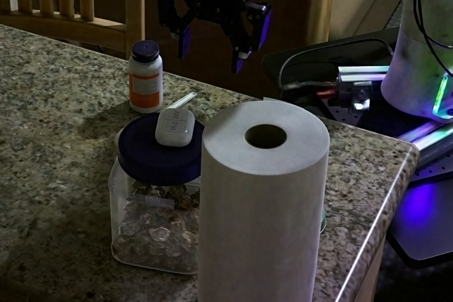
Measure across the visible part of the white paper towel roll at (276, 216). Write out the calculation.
True size ≈ 13.4 cm
Edges: (199, 214), (321, 218)
Size in the image = √((321 − 199)² + (218 − 214)²) = 122 px
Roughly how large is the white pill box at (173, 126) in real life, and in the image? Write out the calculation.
True size ≈ 4.4 cm
Edges: (157, 124), (193, 130)
Size in the image = √((193 − 157)² + (130 − 124)²) = 36 px
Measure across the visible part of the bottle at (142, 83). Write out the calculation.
True size ≈ 4.9 cm
Edges: (129, 83), (162, 83)
Size in the image = 162 − 129 = 33 px
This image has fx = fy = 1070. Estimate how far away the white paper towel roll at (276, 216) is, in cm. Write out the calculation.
Depth = focal length × true size / size in the image = 1070 × 13.4 / 122 = 117.5 cm
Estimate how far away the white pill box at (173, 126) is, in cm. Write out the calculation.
Depth = focal length × true size / size in the image = 1070 × 4.4 / 36 = 130.8 cm
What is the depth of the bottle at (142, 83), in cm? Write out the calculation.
Depth = focal length × true size / size in the image = 1070 × 4.9 / 33 = 158.9 cm
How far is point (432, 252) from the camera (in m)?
1.713
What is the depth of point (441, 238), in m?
1.739
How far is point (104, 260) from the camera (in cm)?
138.5
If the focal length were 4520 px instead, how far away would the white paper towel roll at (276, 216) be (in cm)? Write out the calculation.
Depth = focal length × true size / size in the image = 4520 × 13.4 / 122 = 496.5 cm
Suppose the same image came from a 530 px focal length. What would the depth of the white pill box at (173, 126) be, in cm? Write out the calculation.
Depth = focal length × true size / size in the image = 530 × 4.4 / 36 = 64.8 cm
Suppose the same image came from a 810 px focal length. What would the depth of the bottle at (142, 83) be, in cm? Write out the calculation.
Depth = focal length × true size / size in the image = 810 × 4.9 / 33 = 120.3 cm
